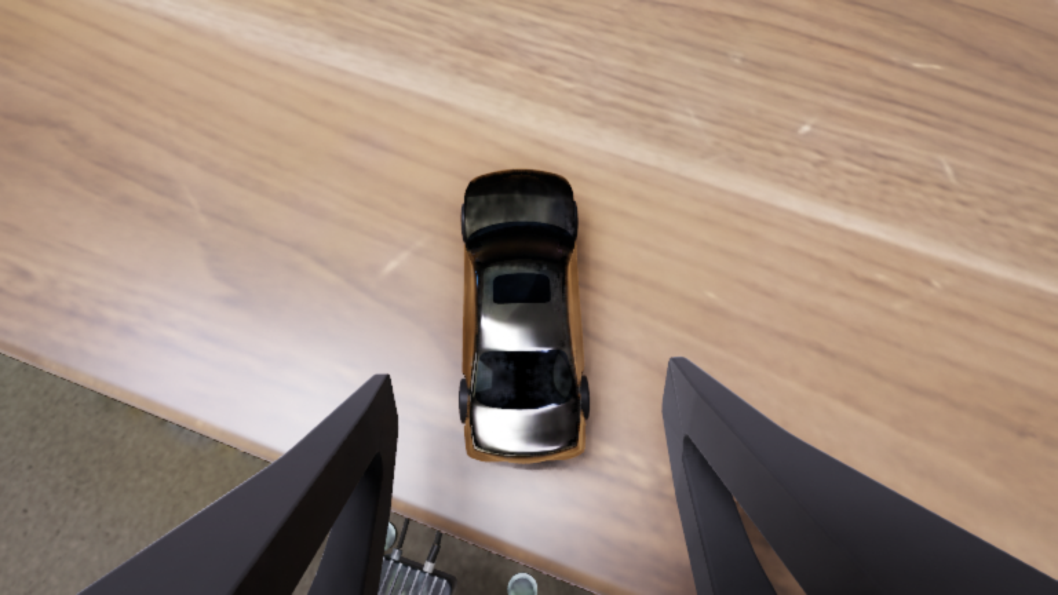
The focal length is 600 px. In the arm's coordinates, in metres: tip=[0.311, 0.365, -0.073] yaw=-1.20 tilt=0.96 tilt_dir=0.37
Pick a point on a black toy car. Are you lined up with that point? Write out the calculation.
Black toy car: at (535, 302)
Where the gripper would land if it went straight down: (528, 401)
Offset right in the image: about 0.002 m
Offset up in the image: about 0.021 m
Image right, in the arm's axes = (cos(yaw), sin(yaw)) = (cos(-1.20), sin(-1.20)) = (0.362, -0.932)
Image up, in the arm's axes = (-sin(yaw), cos(yaw)) = (0.932, 0.362)
Move = offset right * image right + offset up * image up = 0.002 * (0.362, -0.932) + 0.021 * (0.932, 0.362) = (0.020, 0.006) m
Target = tip + move = (0.311, 0.365) + (0.020, 0.006) = (0.331, 0.371) m
Length of the move = sqrt(0.020^2 + 0.006^2) = 0.021 m
Lined up (within 0.02 m)? 0.021 >= 0.02, so no
